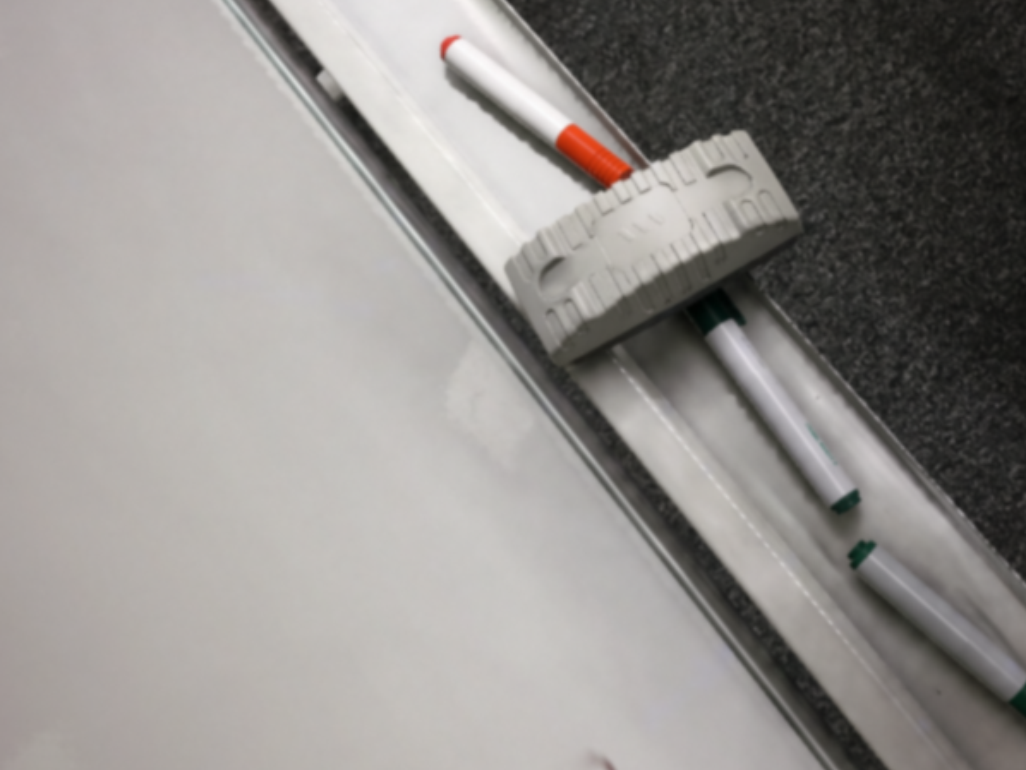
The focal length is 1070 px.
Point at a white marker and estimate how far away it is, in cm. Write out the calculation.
Location: (771, 391)
Edge pixels: (717, 326), (850, 509)
Size in pixels = sqrt((850 - 717)^2 + (509 - 326)^2) = 226 px
True size: about 11.0 cm
Depth = focal length * true size / size in pixels = 1070 * 11.0 / 226 = 52.1 cm
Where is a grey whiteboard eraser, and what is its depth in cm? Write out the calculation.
Location: (649, 225)
Edge pixels: (526, 315), (773, 174)
Size in pixels = sqrt((773 - 526)^2 + (315 - 174)^2) = 284 px
True size: about 13.5 cm
Depth = focal length * true size / size in pixels = 1070 * 13.5 / 284 = 50.9 cm
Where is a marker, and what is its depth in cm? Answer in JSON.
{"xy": [870, 563], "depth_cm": 50.5}
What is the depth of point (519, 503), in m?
0.26
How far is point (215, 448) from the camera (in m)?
0.18
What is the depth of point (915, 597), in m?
0.50
